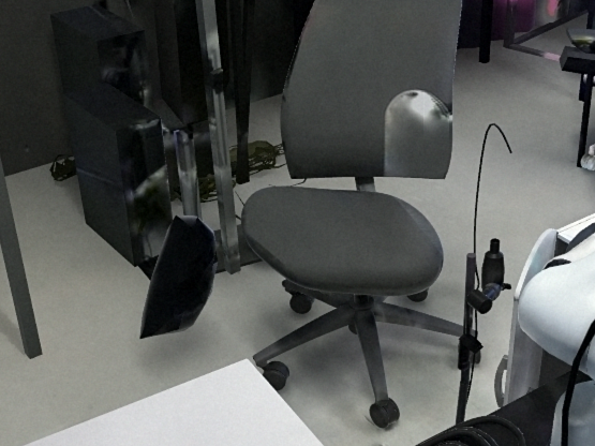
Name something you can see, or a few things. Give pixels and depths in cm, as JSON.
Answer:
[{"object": "grey chair", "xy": [360, 109], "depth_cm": 267.1}]

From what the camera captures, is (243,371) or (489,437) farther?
(243,371)

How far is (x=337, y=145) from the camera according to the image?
2737 mm

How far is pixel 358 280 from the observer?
92.81 inches

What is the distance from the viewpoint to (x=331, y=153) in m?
2.752

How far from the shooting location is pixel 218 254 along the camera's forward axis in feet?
11.171

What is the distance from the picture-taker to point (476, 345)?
1747mm

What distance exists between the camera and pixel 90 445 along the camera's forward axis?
1.686 meters

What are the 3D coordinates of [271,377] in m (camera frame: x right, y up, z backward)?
(-0.072, -0.444, -2.741)

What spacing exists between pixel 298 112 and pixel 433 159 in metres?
0.409

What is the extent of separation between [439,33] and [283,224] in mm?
664

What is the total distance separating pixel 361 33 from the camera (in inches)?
100.65

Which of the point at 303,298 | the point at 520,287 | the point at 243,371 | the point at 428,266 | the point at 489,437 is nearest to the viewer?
the point at 489,437

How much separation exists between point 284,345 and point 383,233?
1.536 feet

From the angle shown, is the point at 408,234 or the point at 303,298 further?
the point at 303,298

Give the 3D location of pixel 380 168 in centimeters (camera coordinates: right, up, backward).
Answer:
(24.1, 15.8, -275.4)

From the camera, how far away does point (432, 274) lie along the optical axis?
93.49 inches

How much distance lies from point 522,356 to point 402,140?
1.007m
